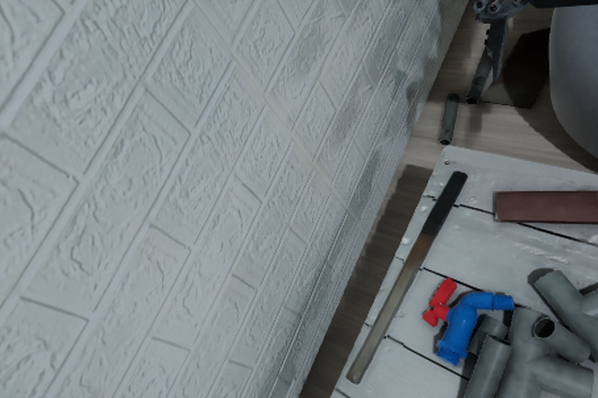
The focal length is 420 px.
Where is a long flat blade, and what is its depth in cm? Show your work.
Location: (435, 215)
Edges: (350, 381), (460, 172)
Size in the image = √((460 − 350)² + (381 − 172)²) = 236 px
Real size ≈ 27.9 cm
Depth = focal length × real size ÷ size in the image = 420 × 27.9 ÷ 236 = 49.7 cm
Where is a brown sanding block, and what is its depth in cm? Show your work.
Location: (567, 208)
Edges: (549, 191), (549, 224)
Size in the image = 224 − 191 = 33 px
Real size ≈ 3.7 cm
Depth = focal length × real size ÷ size in the image = 420 × 3.7 ÷ 33 = 47.1 cm
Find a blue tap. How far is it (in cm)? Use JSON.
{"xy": [453, 348], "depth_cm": 41.1}
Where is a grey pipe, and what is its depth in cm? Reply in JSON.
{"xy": [478, 83], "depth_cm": 82.6}
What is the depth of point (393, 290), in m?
0.488
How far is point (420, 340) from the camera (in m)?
0.452
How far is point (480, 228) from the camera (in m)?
0.477
